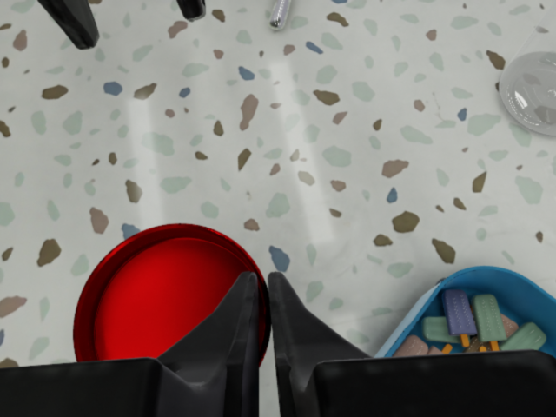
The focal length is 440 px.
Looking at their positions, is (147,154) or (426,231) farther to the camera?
(147,154)

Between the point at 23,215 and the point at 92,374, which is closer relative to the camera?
the point at 92,374

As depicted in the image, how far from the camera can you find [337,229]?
30.0 centimetres

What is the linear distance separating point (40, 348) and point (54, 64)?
21.8 cm

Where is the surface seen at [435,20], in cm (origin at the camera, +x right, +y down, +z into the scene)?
(12.6, -15.0, 35.5)

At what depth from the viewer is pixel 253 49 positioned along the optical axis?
351mm

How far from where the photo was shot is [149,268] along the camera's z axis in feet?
0.537

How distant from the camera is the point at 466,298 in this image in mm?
271

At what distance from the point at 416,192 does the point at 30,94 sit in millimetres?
301

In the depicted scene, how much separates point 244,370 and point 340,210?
23.4 cm

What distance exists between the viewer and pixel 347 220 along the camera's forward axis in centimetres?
30.2

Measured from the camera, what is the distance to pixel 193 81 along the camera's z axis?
34.3cm

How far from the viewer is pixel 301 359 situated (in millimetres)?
79

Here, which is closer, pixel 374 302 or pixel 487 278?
pixel 487 278

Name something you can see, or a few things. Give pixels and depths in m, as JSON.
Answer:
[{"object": "silver metal scoop", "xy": [278, 9], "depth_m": 0.353}, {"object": "ice lolly", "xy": [450, 300], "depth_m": 0.271}]

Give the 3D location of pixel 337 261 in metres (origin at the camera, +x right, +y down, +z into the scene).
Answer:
(0.039, 0.035, 0.293)

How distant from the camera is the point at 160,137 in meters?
0.327

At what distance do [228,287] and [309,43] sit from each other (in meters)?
0.252
